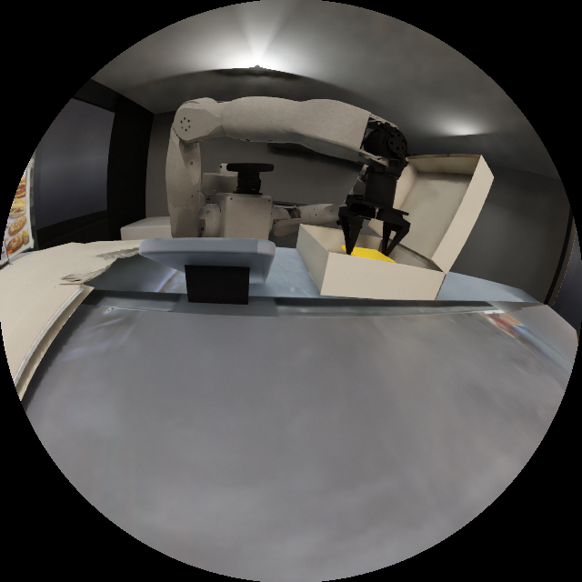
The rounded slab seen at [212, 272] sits 5.5 inches from the camera.
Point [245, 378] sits 3.7 inches from the camera.
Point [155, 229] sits 51.2 inches from the camera.
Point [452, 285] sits 17.2 inches from the camera.
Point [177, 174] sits 17.0 inches from the camera.
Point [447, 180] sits 12.1 inches from the camera.
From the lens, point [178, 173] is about 17.0 inches away.
